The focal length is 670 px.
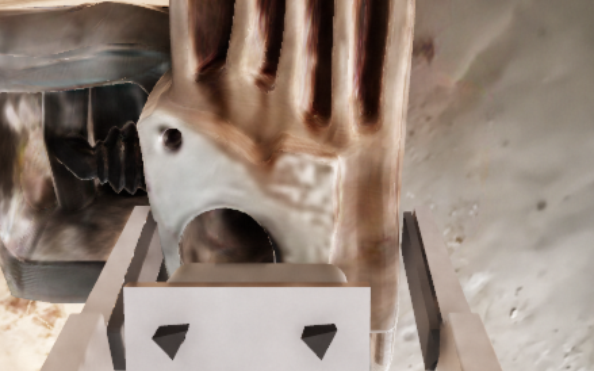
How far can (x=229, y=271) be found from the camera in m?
0.087

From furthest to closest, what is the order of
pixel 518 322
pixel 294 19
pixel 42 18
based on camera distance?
pixel 518 322
pixel 42 18
pixel 294 19

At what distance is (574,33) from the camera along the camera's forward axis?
440 mm

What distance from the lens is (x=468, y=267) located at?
505 mm

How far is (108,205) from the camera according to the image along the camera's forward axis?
0.790 ft

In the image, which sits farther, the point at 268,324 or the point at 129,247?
the point at 129,247

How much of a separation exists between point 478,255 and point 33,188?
1.170 ft

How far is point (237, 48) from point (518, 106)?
338 millimetres

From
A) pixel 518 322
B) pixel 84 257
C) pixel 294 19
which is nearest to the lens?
pixel 294 19

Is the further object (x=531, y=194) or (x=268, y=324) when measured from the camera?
(x=531, y=194)

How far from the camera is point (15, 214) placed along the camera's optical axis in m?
0.226

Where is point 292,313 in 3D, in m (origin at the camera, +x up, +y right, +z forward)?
(-0.014, 0.000, 0.074)

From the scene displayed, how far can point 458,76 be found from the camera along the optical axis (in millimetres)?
418

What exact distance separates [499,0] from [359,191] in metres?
0.289

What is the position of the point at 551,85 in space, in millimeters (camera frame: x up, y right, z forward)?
(68, 174, 454)

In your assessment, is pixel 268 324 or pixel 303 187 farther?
pixel 303 187

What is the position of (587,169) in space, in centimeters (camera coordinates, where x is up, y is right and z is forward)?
(1.2, 22.3, 50.9)

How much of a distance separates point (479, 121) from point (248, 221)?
278 millimetres

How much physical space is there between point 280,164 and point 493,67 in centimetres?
30.8

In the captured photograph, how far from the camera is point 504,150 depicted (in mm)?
464

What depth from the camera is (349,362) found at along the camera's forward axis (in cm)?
7.4

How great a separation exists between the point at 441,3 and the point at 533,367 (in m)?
0.377

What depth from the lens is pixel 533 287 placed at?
55.2 centimetres
